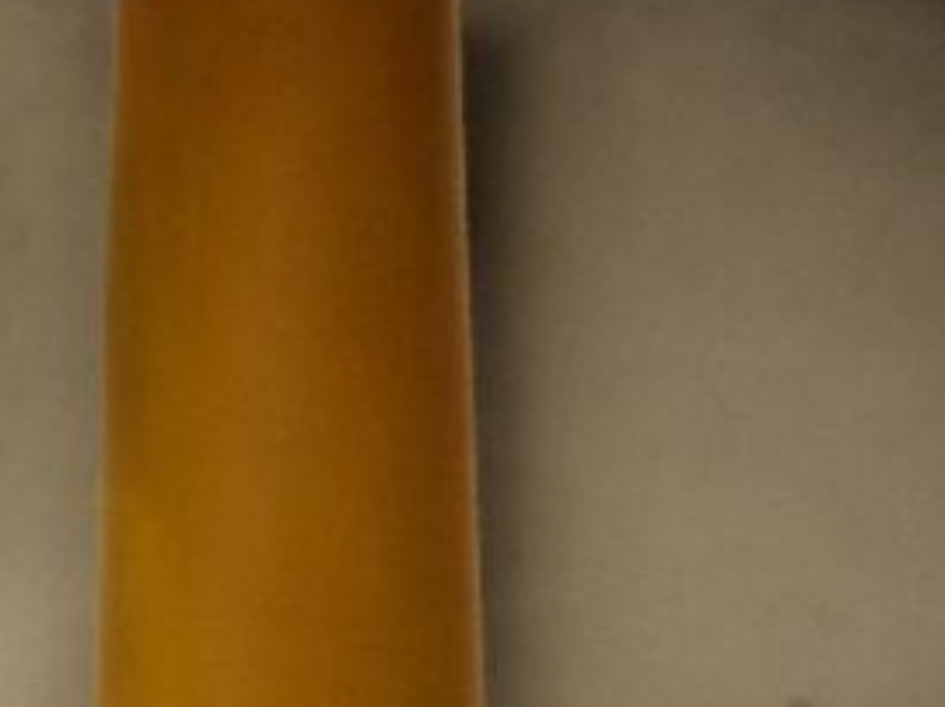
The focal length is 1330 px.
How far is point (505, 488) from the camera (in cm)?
14.4
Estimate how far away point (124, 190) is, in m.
0.123
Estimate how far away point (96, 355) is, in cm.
14.7
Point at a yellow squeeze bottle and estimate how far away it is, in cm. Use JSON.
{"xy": [351, 414], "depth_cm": 11.2}
